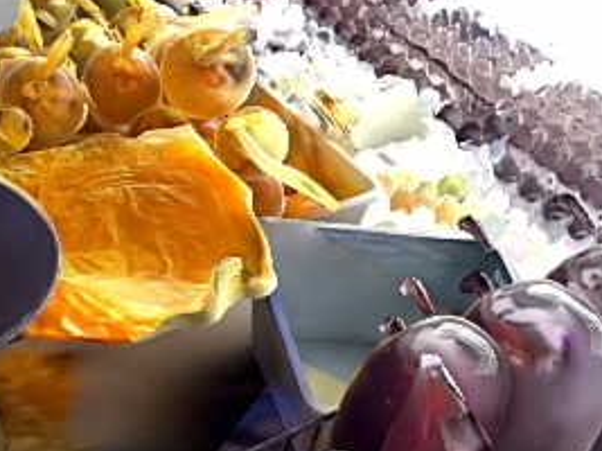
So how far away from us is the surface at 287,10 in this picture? 2.30 m
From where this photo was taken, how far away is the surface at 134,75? 1.53 m
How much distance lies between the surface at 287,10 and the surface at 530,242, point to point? 0.70 m
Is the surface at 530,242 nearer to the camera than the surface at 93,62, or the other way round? the surface at 93,62
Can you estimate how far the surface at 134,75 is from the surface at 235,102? 0.14 m
